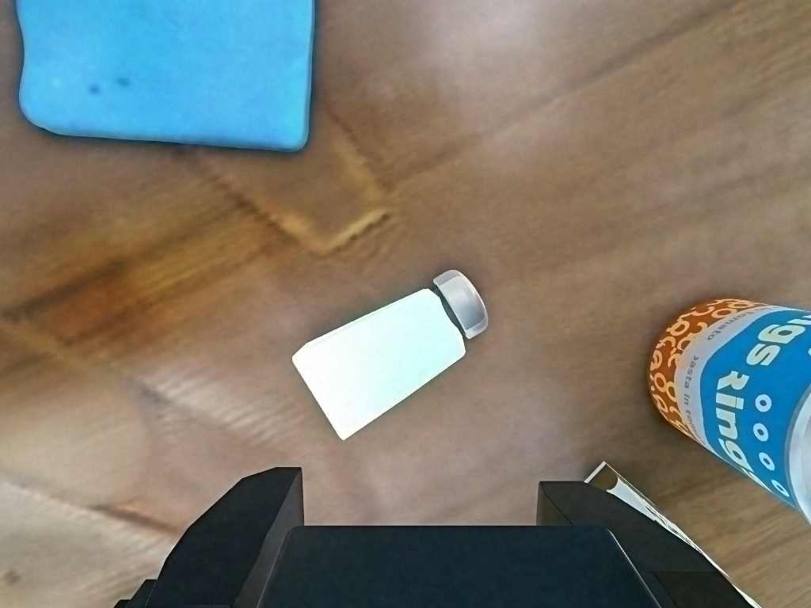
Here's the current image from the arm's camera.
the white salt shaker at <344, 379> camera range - 18.4cm
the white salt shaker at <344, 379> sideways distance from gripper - left by 2.5cm
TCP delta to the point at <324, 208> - left by 3.7cm, up by 7.0cm and forward by 11.0cm
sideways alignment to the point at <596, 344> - right by 7.9cm
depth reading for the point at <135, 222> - 21.0cm
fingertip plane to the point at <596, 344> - 10.8cm
